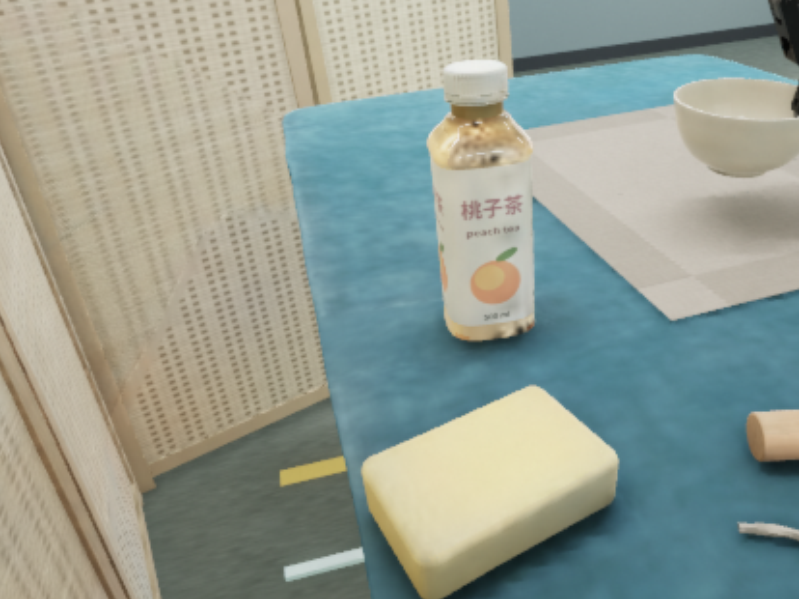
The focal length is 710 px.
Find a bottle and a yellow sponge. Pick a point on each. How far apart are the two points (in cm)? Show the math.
Bottle: at (481, 147), depth ≈ 42.6 cm
Yellow sponge: at (508, 455), depth ≈ 34.4 cm
Offset in the image plane ≈ 16.3 cm
Depth offset = 42.6 - 34.4 = 8.2 cm
Distance = sqrt(offset in the image plane^2 + depth offset^2) = sqrt(16.3^2 + 8.2^2) = 18.2 cm
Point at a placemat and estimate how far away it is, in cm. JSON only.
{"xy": [778, 240], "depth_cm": 58.3}
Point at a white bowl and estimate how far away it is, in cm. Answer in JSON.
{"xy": [726, 143], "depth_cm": 55.3}
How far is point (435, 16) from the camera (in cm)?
141.7
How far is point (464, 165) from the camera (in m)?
0.426
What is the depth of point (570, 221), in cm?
64.4
